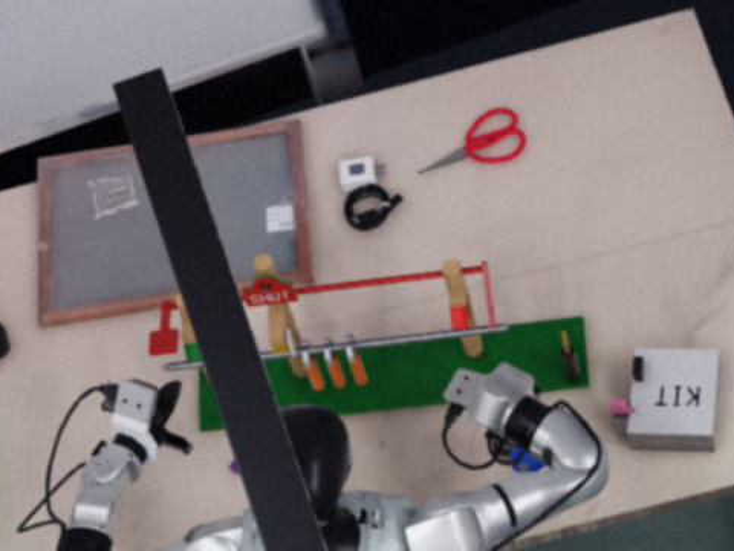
Looking through the camera, the sign located at (288, 288) is about 4.1 meters away.
Measured from the camera, the red scissors located at (499, 133) is 4.4 meters away.
The vector from the sign located at (288, 288) to the point at (517, 205) has a length of 0.5 meters.
The range from the camera to the black coiled cable located at (376, 221) is 4.4 meters.
Seen from the camera, the case located at (652, 414) lies at a depth of 4.1 meters.
The direct distance between the black coiled cable located at (376, 221) and the case located at (652, 414) works out to 0.5 meters.
The camera sees the white charger adapter located at (357, 169) at a depth of 4.4 meters.
